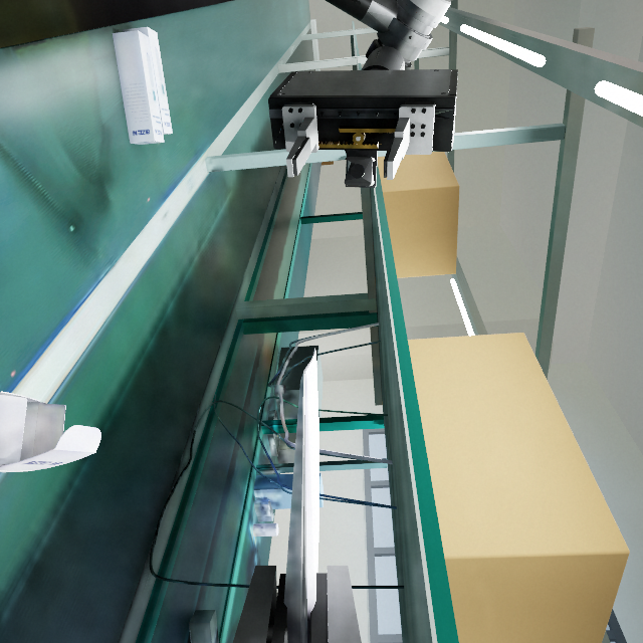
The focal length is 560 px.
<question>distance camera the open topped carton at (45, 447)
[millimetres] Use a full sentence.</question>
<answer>The estimated depth of the open topped carton at (45, 447) from the camera is 357 mm.</answer>
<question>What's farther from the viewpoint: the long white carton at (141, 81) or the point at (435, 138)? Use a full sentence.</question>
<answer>Of the two, the long white carton at (141, 81) and the point at (435, 138), the farther is the long white carton at (141, 81).</answer>
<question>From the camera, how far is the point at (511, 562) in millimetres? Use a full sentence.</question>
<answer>The camera is separated from the point at (511, 562) by 719 mm.</answer>
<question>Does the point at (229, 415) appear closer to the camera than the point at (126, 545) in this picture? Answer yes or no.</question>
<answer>no</answer>
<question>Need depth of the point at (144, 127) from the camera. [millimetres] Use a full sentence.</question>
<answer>The camera's distance to the point at (144, 127) comes out to 965 mm.</answer>
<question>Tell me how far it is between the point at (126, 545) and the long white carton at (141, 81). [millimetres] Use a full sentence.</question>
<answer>The point at (126, 545) and the long white carton at (141, 81) are 755 mm apart.</answer>
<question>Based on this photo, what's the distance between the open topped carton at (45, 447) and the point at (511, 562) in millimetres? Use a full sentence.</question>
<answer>distance from the open topped carton at (45, 447) to the point at (511, 562) is roughly 600 mm</answer>
